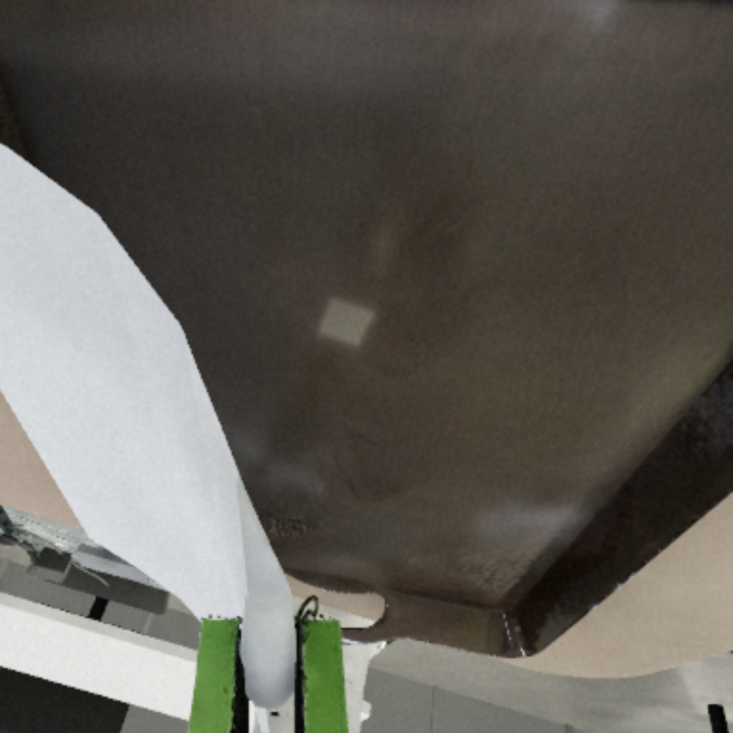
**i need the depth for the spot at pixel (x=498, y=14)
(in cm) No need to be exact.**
16 centimeters.

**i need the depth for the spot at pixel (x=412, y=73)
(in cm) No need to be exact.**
17 centimeters.

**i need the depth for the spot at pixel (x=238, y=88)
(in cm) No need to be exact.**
18 centimeters.

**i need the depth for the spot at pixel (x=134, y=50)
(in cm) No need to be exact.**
17 centimeters.

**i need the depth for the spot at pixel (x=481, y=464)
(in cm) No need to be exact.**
28 centimeters.

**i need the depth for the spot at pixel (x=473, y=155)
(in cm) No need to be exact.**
18 centimeters.

